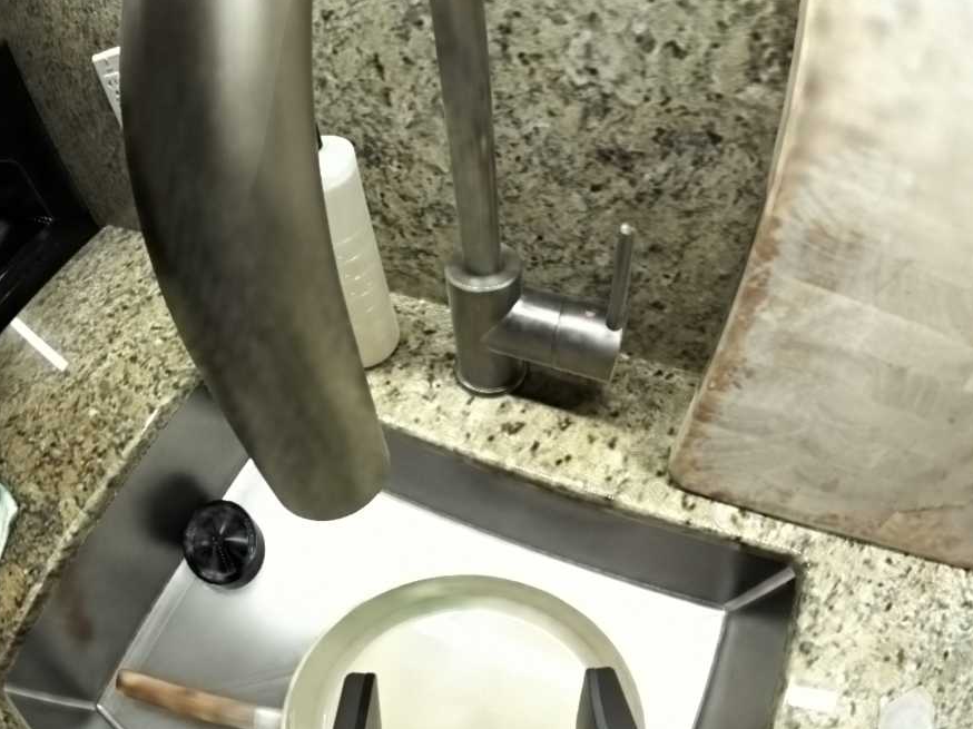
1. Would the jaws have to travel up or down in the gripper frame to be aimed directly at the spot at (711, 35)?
up
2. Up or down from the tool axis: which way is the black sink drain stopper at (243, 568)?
down
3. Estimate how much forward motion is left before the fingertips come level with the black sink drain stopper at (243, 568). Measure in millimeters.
313 mm
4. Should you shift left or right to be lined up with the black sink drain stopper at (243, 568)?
left
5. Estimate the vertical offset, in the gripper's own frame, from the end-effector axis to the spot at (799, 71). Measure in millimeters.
179 mm up
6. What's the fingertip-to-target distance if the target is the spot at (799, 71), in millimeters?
234 mm
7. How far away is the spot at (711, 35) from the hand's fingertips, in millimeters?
273 mm
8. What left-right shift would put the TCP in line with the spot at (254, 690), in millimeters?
192 mm left
